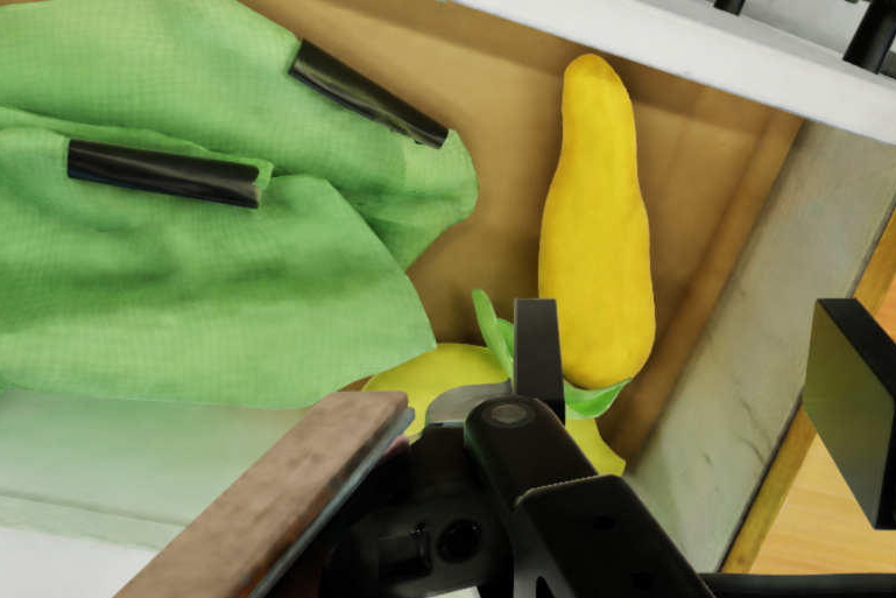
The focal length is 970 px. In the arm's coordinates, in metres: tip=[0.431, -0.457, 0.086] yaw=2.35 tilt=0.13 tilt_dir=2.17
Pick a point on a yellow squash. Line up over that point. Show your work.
Yellow squash: pixel (604, 215)
Where the gripper would land: (546, 135)
Offset right in the picture ≈ 0.012 m
Offset up in the picture ≈ -0.015 m
Picture right, in the arm's axes = (cos(yaw), sin(yaw)) = (cos(2.35), sin(2.35)) = (-0.703, 0.711)
Picture up, in the arm's axes = (-sin(yaw), cos(yaw)) = (-0.711, -0.703)
Move = offset right × picture right + offset up × picture up = 0.012 × (-0.703, 0.711) + (-0.015) × (-0.711, -0.703) = (0.002, 0.019) m
Goal = tip + move = (0.431, -0.457) + (0.002, 0.019) = (0.433, -0.438) m
Distance to move = √(0.002² + 0.019²) = 0.019 m
Already lined up (within 0.02 m)? 0.019 < 0.02, so yes
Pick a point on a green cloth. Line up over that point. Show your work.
Green cloth: pixel (232, 281)
Where the gripper would land: (546, 135)
Offset right in the picture ≈ -0.094 m
Offset up in the picture ≈ -0.031 m
Picture right, in the arm's axes = (cos(yaw), sin(yaw)) = (cos(2.35), sin(2.35)) = (-0.703, 0.711)
Picture up, in the arm's axes = (-sin(yaw), cos(yaw)) = (-0.711, -0.703)
Move = offset right × picture right + offset up × picture up = -0.094 × (-0.703, 0.711) + (-0.031) × (-0.711, -0.703) = (0.088, -0.045) m
Goal = tip + move = (0.431, -0.457) + (0.088, -0.045) = (0.519, -0.502) m
Distance to move = √(0.088² + (-0.045)²) = 0.099 m
Already lined up (within 0.02 m)? 0.099 ≥ 0.02, so no
